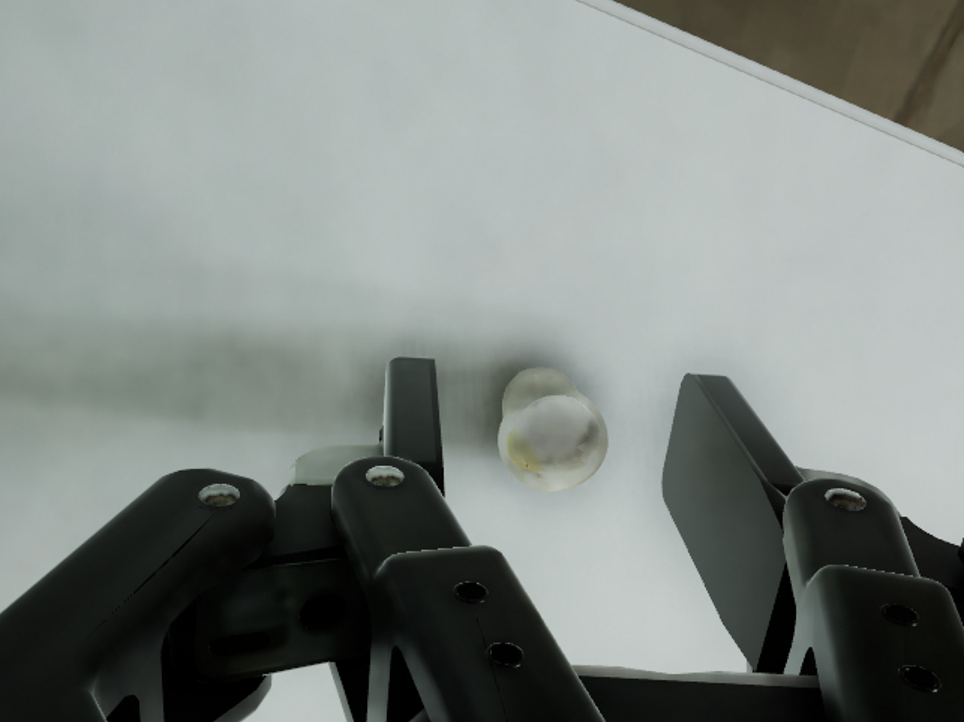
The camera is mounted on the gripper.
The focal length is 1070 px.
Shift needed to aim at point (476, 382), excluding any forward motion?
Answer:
1.1 cm left, 0.3 cm up
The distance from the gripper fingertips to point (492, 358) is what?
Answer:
~1.4 cm
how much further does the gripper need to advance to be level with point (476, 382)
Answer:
~0.9 cm
